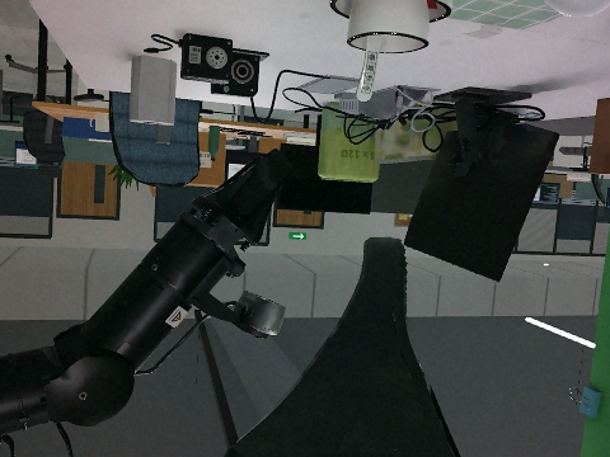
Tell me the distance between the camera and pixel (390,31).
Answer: 0.51 meters
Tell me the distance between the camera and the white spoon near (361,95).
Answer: 0.59 meters
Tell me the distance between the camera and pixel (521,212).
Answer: 1.19 meters
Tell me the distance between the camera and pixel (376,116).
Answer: 1.48 meters
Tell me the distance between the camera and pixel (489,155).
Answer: 1.34 meters
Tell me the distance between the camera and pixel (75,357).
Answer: 0.44 meters
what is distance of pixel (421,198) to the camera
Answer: 1.64 meters
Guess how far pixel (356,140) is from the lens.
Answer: 1.79 meters
